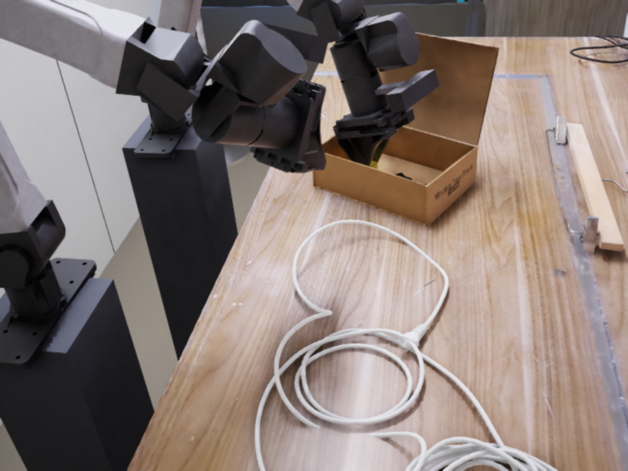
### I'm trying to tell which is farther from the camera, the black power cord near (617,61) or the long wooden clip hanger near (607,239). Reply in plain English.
The black power cord is the more distant one.

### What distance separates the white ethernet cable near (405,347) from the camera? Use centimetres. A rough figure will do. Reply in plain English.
Depth: 78 cm.

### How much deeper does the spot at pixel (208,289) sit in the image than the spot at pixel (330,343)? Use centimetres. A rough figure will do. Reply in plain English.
61 cm farther.

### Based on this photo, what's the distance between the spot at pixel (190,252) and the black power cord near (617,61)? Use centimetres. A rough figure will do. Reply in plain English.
It comes to 92 cm.

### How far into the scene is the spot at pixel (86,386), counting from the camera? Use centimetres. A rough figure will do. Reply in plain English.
I'd say 89 cm.

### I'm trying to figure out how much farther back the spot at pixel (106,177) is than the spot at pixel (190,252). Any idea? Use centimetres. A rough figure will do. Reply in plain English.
The spot at pixel (106,177) is farther by 102 cm.

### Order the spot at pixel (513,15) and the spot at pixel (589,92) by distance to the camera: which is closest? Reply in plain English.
The spot at pixel (589,92) is closest.

